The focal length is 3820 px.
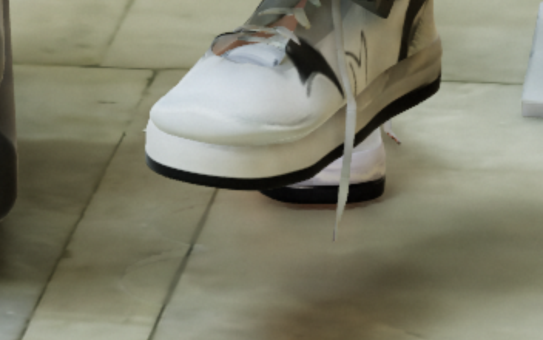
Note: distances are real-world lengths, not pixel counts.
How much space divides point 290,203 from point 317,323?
222mm

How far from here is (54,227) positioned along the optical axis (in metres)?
2.599

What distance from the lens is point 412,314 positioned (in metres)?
2.448

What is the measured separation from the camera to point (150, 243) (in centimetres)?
257.1

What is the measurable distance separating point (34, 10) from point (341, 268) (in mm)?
638

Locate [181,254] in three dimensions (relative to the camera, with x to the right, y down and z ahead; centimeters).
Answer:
(-6.0, 5.6, 255.1)

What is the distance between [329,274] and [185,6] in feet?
2.042

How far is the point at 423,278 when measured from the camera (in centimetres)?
250.9

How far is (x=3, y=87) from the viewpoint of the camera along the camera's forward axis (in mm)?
2573

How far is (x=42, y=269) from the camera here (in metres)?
2.523

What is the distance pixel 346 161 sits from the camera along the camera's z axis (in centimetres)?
232.6

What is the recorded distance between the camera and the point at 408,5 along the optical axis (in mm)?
2411

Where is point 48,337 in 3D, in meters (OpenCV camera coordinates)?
(-0.140, 0.105, 2.408)

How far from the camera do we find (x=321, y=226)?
2.604 metres

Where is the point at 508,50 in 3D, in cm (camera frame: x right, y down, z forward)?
(18.5, -9.3, 298.7)

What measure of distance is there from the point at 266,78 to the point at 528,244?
0.352 m
